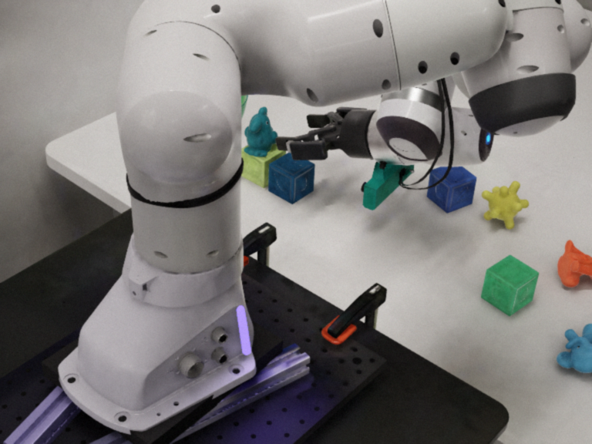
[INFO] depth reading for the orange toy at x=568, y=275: 1.4 metres
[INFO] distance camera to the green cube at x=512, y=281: 1.4 metres
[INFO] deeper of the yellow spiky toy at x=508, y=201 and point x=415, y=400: The yellow spiky toy at x=508, y=201
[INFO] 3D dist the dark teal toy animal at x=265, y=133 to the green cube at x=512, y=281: 0.5 metres
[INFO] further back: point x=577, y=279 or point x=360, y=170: Point x=360, y=170
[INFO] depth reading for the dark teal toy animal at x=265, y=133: 1.6 metres
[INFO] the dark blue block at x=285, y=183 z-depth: 1.6 metres
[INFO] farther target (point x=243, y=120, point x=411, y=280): Point x=243, y=120
